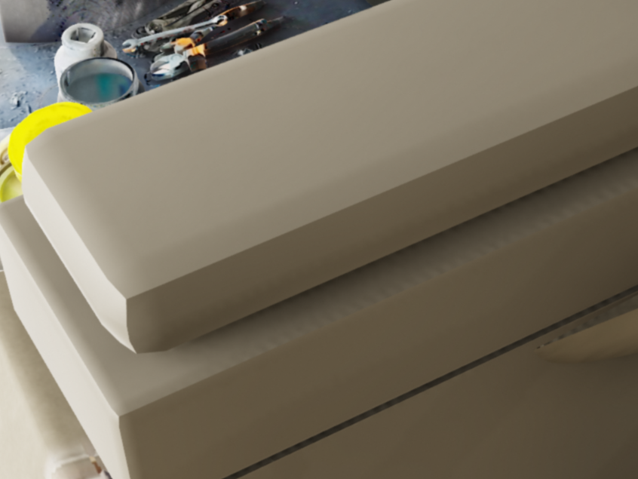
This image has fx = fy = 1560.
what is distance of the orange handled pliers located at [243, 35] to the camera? 65.3 inches
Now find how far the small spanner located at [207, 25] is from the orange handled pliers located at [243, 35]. 1.6 inches
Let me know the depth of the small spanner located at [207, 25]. 65.6 inches
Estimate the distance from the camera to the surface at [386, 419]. 34.9 inches
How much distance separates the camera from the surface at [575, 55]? 33.9 inches
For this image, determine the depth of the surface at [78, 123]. 33.2 inches
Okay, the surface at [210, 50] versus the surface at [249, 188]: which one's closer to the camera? The surface at [249, 188]
